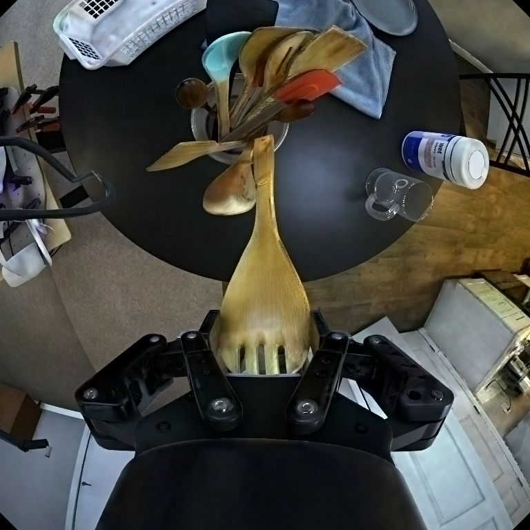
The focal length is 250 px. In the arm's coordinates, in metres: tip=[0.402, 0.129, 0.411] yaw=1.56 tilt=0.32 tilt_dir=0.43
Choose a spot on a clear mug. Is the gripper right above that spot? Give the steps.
Clear mug: at (399, 190)
Going straight down, the gripper lands at: (237, 191)
Error right in the picture ≈ 0.316 m
Error up in the picture ≈ 0.034 m
Picture right, in the arm's axes = (cos(yaw), sin(yaw)) = (cos(1.56), sin(1.56)) = (0.011, 1.000)
Picture up, in the arm's axes = (-sin(yaw), cos(yaw)) = (-1.000, 0.011)
Move = error right · picture right + error up · picture up = 0.316 · (0.011, 1.000) + 0.034 · (-1.000, 0.011) = (-0.031, 0.316) m
New position = tip + move = (0.402, 0.129) + (-0.031, 0.316) = (0.371, 0.445) m
Length of the move = √((-0.031)² + 0.316²) = 0.318 m
Lined up (within 0.02 m)? 0.318 ≥ 0.02, so no
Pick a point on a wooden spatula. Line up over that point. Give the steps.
Wooden spatula: at (333, 43)
Going straight down, the gripper lands at: (237, 191)
Error right in the picture ≈ 0.095 m
Error up in the picture ≈ 0.233 m
Picture right, in the arm's axes = (cos(yaw), sin(yaw)) = (cos(1.56), sin(1.56)) = (0.011, 1.000)
Picture up, in the arm's axes = (-sin(yaw), cos(yaw)) = (-1.000, 0.011)
Move = error right · picture right + error up · picture up = 0.095 · (0.011, 1.000) + 0.233 · (-1.000, 0.011) = (-0.232, 0.098) m
New position = tip + move = (0.402, 0.129) + (-0.232, 0.098) = (0.170, 0.227) m
Length of the move = √((-0.232)² + 0.098²) = 0.252 m
Already lined up (within 0.02 m)? 0.252 ≥ 0.02, so no
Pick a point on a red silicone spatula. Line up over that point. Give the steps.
Red silicone spatula: at (301, 89)
Going straight down, the gripper lands at: (237, 191)
Error right in the picture ≈ 0.080 m
Error up in the picture ≈ 0.186 m
Picture right, in the arm's axes = (cos(yaw), sin(yaw)) = (cos(1.56), sin(1.56)) = (0.011, 1.000)
Picture up, in the arm's axes = (-sin(yaw), cos(yaw)) = (-1.000, 0.011)
Move = error right · picture right + error up · picture up = 0.080 · (0.011, 1.000) + 0.186 · (-1.000, 0.011) = (-0.185, 0.082) m
New position = tip + move = (0.402, 0.129) + (-0.185, 0.082) = (0.217, 0.211) m
Length of the move = √((-0.185)² + 0.082²) = 0.202 m
Already lined up (within 0.02 m)? 0.202 ≥ 0.02, so no
